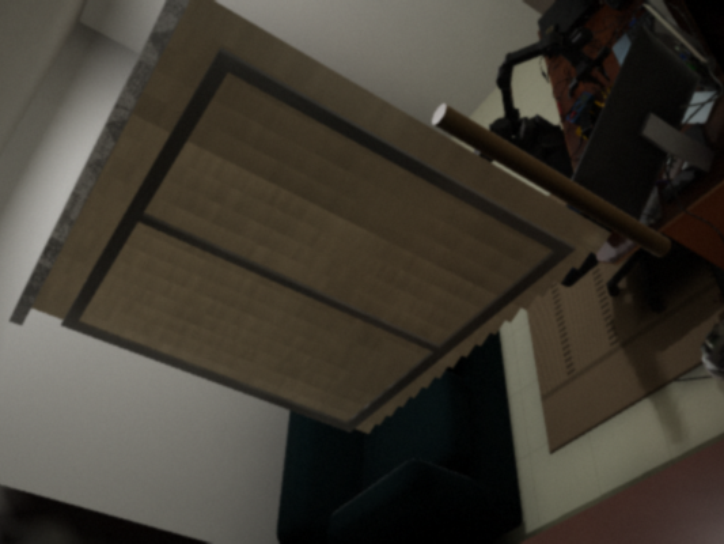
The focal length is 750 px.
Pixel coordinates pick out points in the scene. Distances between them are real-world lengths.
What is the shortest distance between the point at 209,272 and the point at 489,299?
33.63 inches

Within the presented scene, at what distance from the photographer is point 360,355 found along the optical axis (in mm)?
2519

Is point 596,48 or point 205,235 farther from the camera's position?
point 596,48

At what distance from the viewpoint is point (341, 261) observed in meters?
2.185

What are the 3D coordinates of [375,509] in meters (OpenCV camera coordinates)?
(0.059, 1.034, 3.274)

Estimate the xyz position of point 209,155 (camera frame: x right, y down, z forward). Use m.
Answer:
(-0.393, -0.300, 1.944)

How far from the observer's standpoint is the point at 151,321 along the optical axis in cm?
241.2

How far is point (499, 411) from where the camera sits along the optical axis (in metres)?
3.660

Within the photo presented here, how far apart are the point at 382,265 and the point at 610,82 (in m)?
1.269

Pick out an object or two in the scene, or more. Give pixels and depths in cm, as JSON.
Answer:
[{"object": "waste bin", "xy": [723, 357], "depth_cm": 254.8}, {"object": "black monitor", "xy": [620, 180], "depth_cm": 214.4}]

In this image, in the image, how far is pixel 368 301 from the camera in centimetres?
233.0

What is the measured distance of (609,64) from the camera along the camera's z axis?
2.873 metres

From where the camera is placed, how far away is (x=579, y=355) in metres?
3.454

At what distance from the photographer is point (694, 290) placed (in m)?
3.022

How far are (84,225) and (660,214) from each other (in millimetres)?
1701

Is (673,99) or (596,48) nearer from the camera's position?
(673,99)

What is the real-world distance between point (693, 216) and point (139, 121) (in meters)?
1.632
